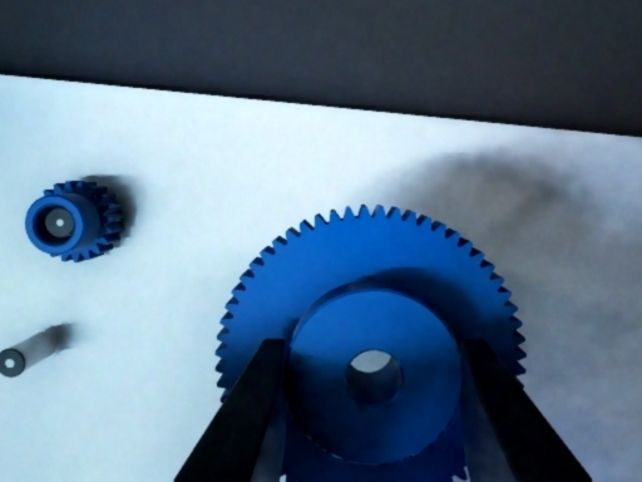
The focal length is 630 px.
What depth would a depth sensor at the camera report for pixel <100, 357>?

~18.7 centimeters

how far away is pixel <271, 303> from the camera in this shot

~12.6 centimeters

In this picture, how far from the camera is pixel <208, 129>?

~17.9 centimeters

How far does the camera sit from pixel <424, 264>?

~12.4 centimeters

